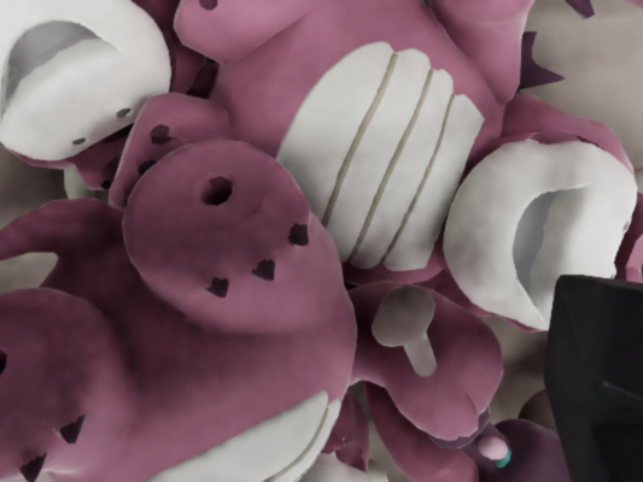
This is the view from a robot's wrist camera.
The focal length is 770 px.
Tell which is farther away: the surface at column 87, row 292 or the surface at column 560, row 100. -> The surface at column 560, row 100
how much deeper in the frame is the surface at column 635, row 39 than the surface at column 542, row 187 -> 26mm
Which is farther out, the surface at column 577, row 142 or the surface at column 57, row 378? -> The surface at column 577, row 142
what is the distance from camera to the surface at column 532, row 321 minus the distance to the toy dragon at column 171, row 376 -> 30mm
